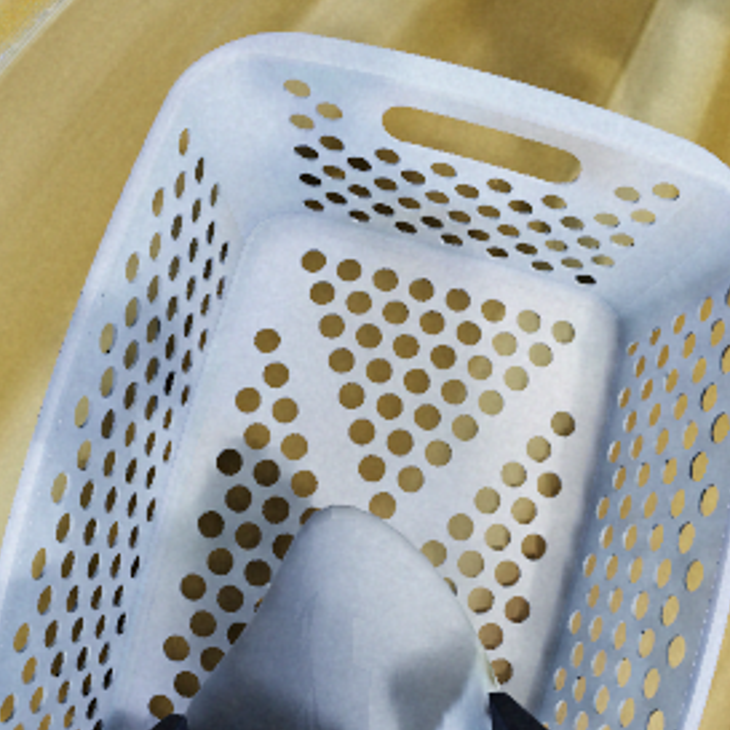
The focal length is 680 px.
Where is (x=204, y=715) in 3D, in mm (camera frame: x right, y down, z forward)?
(-27, 58, 100)

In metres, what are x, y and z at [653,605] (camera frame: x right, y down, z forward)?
(0.083, 0.067, 0.172)

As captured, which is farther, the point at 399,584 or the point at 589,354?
the point at 589,354

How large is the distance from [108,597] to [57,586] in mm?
34

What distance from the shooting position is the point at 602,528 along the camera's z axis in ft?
0.718

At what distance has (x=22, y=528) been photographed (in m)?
0.146

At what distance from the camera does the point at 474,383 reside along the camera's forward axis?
245 mm

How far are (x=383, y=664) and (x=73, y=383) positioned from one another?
0.108m

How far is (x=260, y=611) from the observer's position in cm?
10.8

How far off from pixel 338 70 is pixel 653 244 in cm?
11.6

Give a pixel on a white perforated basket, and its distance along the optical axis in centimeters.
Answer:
(720, 217), 18.5 centimeters

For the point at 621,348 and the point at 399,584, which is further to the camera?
the point at 621,348

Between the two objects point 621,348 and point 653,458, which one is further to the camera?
point 621,348

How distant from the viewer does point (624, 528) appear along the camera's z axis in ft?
0.671

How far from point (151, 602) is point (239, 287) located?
4.74 inches

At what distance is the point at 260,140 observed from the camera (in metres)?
0.217

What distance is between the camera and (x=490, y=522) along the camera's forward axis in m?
0.232

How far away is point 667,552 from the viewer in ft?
0.575
